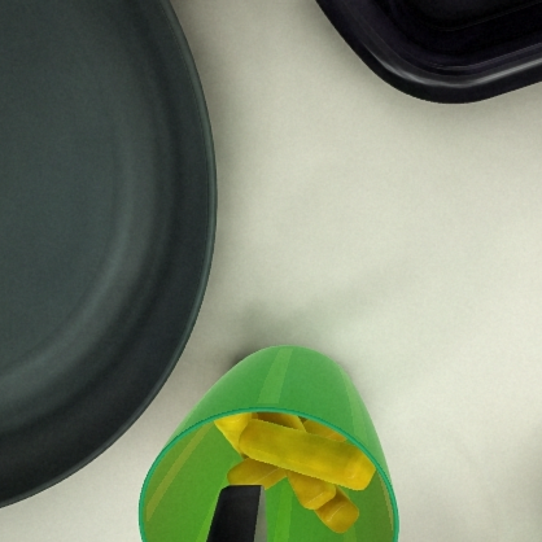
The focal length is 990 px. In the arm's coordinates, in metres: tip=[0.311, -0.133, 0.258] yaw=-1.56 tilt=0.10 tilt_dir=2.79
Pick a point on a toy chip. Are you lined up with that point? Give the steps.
Toy chip: at (294, 453)
Where the gripper would land: (446, 222)
Gap right in the picture ≈ -0.050 m
Gap up in the picture ≈ -0.058 m
Picture right, in the arm's axes = (cos(yaw), sin(yaw)) = (cos(-1.56), sin(-1.56)) = (0.011, -1.000)
Picture up, in the arm's axes = (-sin(yaw), cos(yaw)) = (1.000, 0.011)
Move = gap right × picture right + gap up × picture up = -0.050 × (0.011, -1.000) + (-0.058) × (1.000, 0.011) = (-0.059, 0.049) m
Goal = tip + move = (0.311, -0.133) + (-0.059, 0.049) = (0.252, -0.084) m
Distance to move = √((-0.059)² + 0.049²) = 0.077 m
Lined up (within 0.02 m)? 0.077 ≥ 0.02, so no
